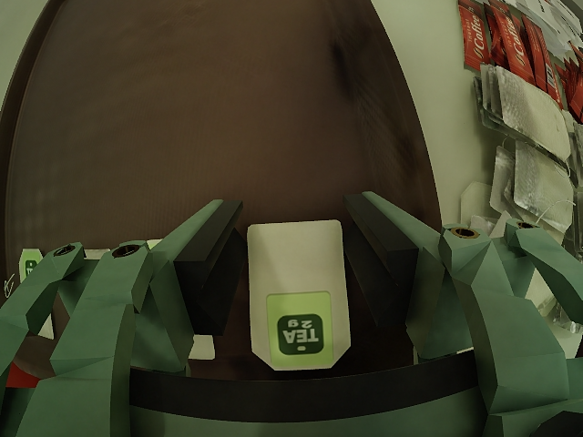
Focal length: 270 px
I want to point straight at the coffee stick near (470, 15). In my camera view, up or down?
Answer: up
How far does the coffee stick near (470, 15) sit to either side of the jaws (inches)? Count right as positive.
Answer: 5.7
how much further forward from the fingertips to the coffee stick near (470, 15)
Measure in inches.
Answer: 3.2
